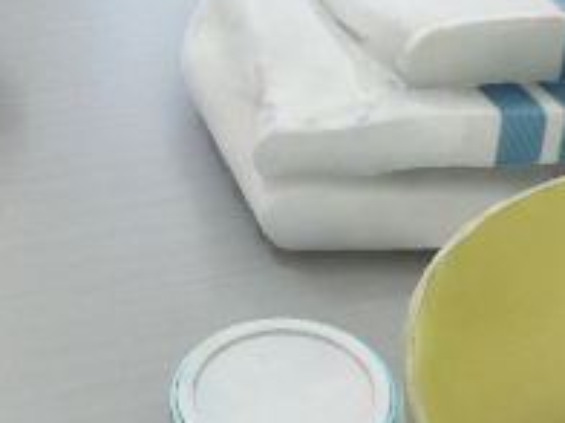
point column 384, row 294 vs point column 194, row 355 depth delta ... 15.5 cm
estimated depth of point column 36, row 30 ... 51.2 cm
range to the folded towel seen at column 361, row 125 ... 37.8 cm
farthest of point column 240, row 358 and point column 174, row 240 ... point column 174, row 240
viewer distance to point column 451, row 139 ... 38.3 cm
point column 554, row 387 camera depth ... 31.2 cm
